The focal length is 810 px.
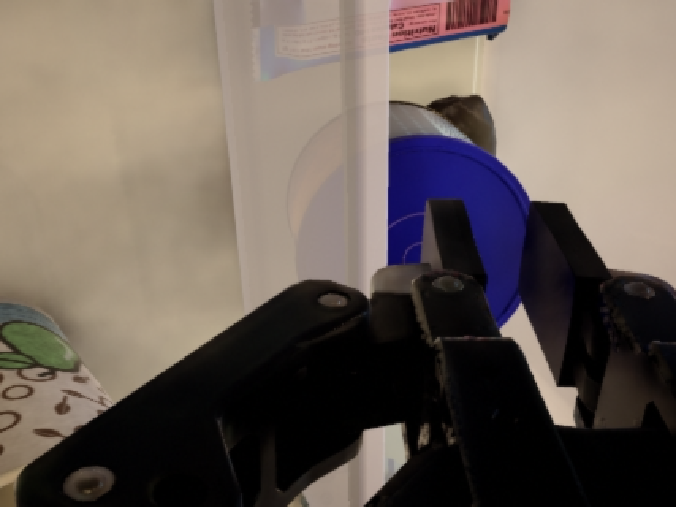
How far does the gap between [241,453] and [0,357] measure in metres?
0.180

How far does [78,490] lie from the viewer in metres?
0.083

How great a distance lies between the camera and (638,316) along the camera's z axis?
11.9cm

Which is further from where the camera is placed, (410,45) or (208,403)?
(410,45)

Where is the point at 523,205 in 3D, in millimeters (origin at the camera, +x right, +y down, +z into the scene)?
(65, -17, 284)

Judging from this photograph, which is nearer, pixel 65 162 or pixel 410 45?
pixel 65 162

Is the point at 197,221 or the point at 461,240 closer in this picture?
the point at 461,240

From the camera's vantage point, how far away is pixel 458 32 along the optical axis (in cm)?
32.7

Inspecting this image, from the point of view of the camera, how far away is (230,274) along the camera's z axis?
0.353m

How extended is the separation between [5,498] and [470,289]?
0.240 meters

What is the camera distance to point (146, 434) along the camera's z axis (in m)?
0.092

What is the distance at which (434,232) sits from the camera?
0.151 m

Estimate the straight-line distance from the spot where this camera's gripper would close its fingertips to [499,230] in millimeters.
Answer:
118

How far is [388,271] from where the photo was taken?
14.3 centimetres

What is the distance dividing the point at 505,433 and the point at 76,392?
195 mm

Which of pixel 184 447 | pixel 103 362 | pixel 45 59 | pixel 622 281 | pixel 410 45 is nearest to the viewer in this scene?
pixel 184 447

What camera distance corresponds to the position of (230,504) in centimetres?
8.3

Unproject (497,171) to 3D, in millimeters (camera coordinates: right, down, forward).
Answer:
(55, -28, 278)

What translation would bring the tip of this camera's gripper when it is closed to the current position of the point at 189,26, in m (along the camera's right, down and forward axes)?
(-0.086, -0.080, 0.122)

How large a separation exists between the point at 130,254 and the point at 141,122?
5.4cm

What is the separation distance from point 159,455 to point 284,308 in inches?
1.37

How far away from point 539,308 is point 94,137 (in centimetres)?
19.5

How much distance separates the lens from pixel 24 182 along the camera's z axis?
0.291 m

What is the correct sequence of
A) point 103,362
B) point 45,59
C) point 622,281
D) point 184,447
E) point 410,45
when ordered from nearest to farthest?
point 184,447
point 622,281
point 45,59
point 410,45
point 103,362

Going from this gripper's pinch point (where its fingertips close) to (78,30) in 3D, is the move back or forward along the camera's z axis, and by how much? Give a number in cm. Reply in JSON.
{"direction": "forward", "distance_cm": 10.4}

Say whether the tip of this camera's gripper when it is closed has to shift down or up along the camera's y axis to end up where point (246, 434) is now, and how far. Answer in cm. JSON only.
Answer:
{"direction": "down", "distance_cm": 2.5}

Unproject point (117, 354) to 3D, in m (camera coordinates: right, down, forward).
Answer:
(-0.092, 0.042, 0.343)
